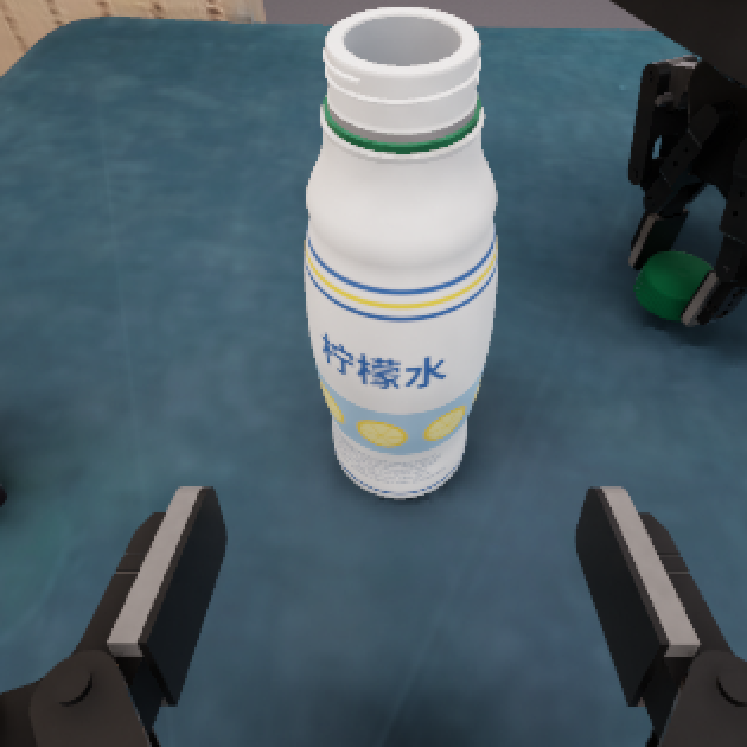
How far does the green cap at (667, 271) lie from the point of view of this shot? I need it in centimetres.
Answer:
29.8cm
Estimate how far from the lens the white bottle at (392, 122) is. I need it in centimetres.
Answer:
11.3cm
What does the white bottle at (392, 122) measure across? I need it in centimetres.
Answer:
5.5cm
